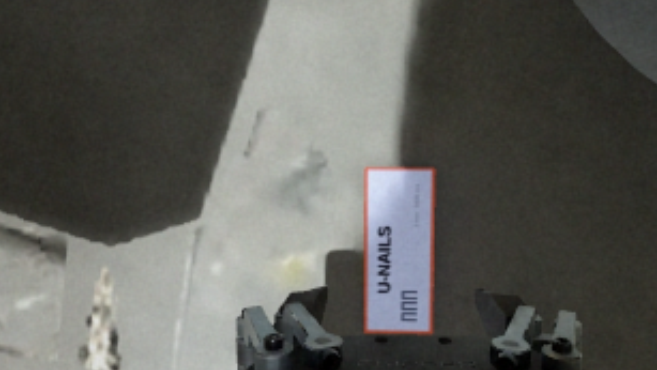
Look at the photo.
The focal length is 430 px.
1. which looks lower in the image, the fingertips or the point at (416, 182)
The fingertips are lower in the image.
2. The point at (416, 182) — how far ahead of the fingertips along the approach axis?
Looking down the gripper's axis, the fingertips are behind the point at (416, 182) by 3.6 cm.
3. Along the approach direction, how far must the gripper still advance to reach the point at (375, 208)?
The remaining forward travel before the fingers are even with the point at (375, 208) is 3.7 cm.
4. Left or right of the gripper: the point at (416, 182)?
The lateral correction needed for the point at (416, 182) is to the right.
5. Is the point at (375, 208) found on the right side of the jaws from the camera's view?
No.
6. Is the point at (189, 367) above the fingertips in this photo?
No.
